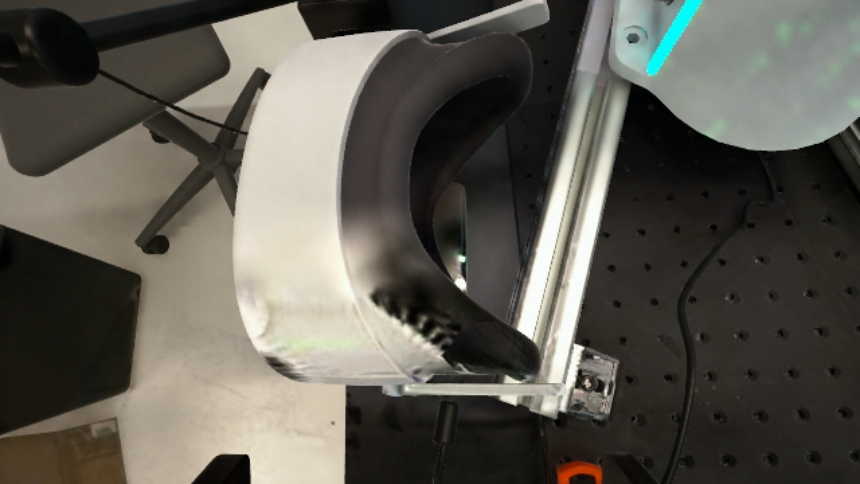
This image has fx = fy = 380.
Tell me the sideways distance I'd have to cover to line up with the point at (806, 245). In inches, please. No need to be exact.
11 in to the right
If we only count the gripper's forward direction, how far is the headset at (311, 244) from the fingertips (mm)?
43 mm
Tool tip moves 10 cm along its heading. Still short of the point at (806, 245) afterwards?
yep
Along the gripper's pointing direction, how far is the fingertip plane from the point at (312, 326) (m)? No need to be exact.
0.04 m
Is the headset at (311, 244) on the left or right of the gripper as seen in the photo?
left
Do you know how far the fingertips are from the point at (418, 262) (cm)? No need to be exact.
6 cm
